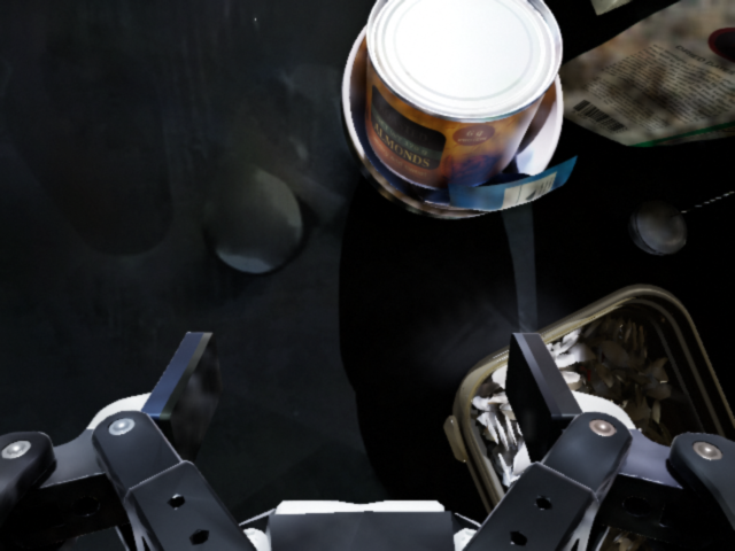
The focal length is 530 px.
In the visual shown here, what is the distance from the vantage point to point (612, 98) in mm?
300

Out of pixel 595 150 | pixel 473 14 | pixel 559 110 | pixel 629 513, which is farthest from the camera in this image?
pixel 595 150

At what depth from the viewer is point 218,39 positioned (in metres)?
0.305

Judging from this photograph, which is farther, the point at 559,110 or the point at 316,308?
the point at 316,308

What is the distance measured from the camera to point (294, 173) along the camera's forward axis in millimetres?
312

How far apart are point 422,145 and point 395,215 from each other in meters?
0.083

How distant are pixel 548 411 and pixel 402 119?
0.505 ft

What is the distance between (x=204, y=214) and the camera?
0.302 meters

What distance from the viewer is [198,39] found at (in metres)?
0.303

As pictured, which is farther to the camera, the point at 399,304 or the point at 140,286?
the point at 399,304

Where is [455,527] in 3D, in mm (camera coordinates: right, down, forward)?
(15, 44, 93)

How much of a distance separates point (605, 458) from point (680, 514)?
23 mm

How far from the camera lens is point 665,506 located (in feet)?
0.353

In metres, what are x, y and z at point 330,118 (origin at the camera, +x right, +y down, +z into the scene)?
(-0.022, -0.093, 0.316)

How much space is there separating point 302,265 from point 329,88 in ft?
0.349

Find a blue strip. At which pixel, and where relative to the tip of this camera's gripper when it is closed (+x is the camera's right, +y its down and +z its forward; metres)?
(474, 196), offset (0.052, -0.056, 0.082)

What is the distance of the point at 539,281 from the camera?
1.110ft

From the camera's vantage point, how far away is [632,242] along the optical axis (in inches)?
13.80
